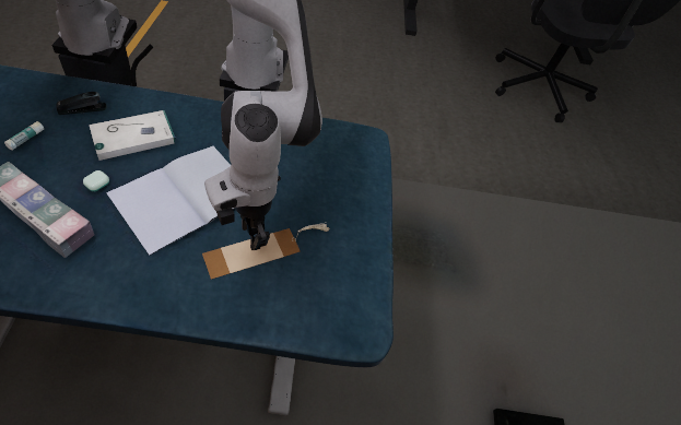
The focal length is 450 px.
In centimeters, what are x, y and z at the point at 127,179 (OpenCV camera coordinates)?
(-51.7, -8.0, 107.1)

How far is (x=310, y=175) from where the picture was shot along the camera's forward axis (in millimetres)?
1179

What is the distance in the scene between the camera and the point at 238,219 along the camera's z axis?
3.474 feet

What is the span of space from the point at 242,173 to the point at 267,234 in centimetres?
16.5

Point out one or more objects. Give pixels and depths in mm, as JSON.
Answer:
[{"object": "black box", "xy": [517, 421], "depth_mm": 1615}, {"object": "open white notebook", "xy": [150, 198], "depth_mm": 1043}, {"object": "white box", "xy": [124, 141], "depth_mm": 1111}, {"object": "black stapler", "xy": [85, 98], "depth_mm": 1148}]

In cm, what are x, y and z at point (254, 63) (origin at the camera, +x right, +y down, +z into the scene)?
(-24.3, -41.7, 126.6)

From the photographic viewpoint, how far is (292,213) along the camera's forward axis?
109.5cm

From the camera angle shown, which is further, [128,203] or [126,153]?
[126,153]

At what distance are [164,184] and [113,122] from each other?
9.46 inches

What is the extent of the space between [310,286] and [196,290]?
0.799ft

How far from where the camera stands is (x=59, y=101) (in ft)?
3.77

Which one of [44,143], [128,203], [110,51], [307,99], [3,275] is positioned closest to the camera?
[307,99]

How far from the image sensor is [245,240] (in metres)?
1.02

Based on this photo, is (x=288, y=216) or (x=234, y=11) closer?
(x=288, y=216)

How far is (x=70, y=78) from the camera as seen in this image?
1.25m

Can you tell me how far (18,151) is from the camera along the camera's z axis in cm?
106.5

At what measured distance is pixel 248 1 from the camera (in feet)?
2.38

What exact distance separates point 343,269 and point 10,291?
2.245 feet
